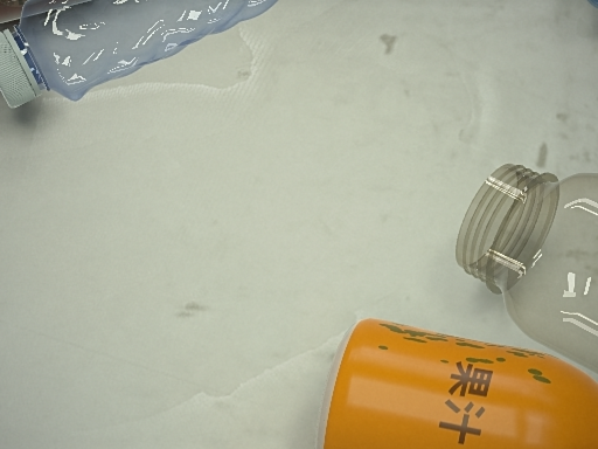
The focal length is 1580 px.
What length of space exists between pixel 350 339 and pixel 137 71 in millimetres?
221

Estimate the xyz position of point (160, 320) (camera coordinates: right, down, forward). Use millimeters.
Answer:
(-54, 38, 622)

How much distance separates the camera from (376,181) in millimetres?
649

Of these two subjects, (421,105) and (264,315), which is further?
(421,105)

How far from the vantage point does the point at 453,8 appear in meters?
0.70

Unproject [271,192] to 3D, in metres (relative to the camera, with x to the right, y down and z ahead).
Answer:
(-0.011, -0.013, 0.652)

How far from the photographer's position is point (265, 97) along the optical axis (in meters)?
0.68

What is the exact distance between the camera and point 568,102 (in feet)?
2.17

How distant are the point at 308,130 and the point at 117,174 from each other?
83 millimetres

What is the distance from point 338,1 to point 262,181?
104 mm

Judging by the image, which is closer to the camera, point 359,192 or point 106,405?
point 106,405

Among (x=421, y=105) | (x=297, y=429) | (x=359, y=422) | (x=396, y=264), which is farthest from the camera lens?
(x=421, y=105)

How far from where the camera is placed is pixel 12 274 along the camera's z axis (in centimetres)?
64.4

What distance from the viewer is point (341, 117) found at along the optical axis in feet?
2.20

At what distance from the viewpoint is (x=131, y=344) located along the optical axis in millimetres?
617

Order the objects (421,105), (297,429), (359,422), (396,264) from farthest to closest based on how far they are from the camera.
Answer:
(421,105), (396,264), (297,429), (359,422)

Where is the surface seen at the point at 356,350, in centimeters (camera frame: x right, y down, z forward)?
(1.9, 4.2, 52.5)

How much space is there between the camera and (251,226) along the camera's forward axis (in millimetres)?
643

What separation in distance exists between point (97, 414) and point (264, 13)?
0.21 m

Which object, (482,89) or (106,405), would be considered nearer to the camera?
(106,405)

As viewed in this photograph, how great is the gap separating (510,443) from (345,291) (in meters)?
0.13

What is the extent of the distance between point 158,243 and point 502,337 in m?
0.15

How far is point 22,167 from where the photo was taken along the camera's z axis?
0.68 m
